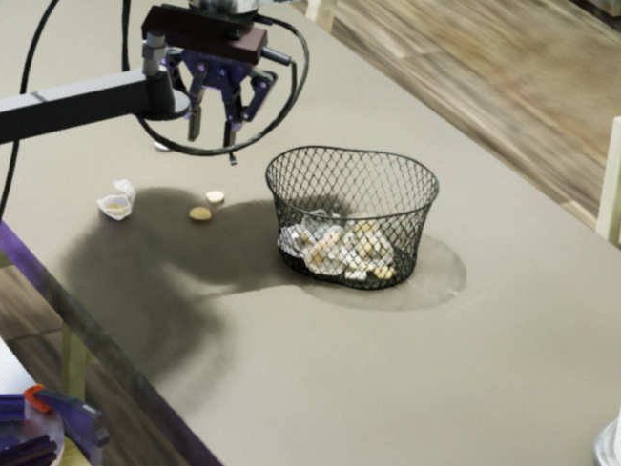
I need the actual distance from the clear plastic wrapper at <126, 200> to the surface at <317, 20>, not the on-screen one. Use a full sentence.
As the crow flies, the clear plastic wrapper at <126, 200> to the surface at <317, 20> is 0.96 m.

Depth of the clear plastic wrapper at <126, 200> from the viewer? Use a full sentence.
The estimated depth of the clear plastic wrapper at <126, 200> from the camera is 2.37 m.

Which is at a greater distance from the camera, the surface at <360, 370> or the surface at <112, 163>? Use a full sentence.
In terms of distance to the camera, between the surface at <360, 370> and the surface at <112, 163> the larger belongs to the surface at <112, 163>.

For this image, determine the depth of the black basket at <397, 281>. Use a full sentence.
The estimated depth of the black basket at <397, 281> from the camera is 2.32 m.

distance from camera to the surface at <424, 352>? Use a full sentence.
The surface at <424, 352> has a depth from the camera of 2.20 m.

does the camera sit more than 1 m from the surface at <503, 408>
yes

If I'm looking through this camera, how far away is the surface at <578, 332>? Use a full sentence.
Seen from the camera, the surface at <578, 332> lies at a depth of 2.26 m.

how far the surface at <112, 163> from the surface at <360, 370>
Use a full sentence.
The actual distance between the surface at <112, 163> and the surface at <360, 370> is close to 0.51 m.

